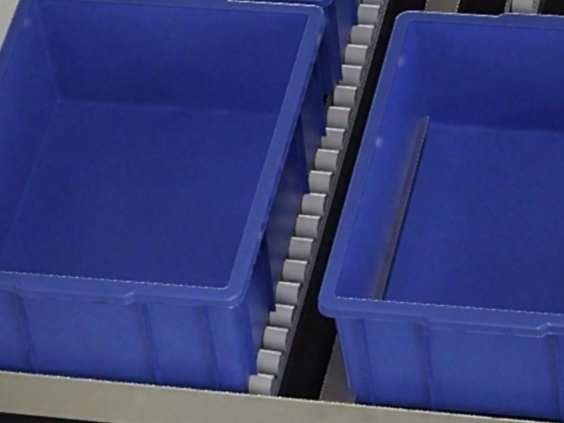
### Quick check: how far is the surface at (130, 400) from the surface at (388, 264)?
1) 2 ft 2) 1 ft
2

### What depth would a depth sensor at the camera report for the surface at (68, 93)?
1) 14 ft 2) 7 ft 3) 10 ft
1

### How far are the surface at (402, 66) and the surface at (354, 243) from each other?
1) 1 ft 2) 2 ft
1

